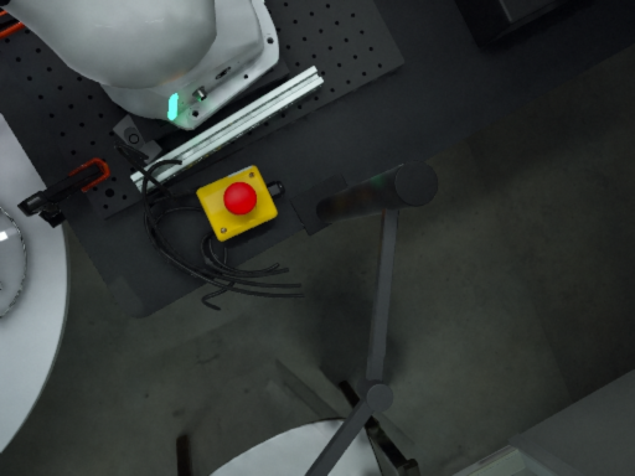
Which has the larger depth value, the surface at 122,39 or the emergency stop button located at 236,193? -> The emergency stop button located at 236,193.
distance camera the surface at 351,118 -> Around 73.4cm.
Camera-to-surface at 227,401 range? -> Around 161.7cm.
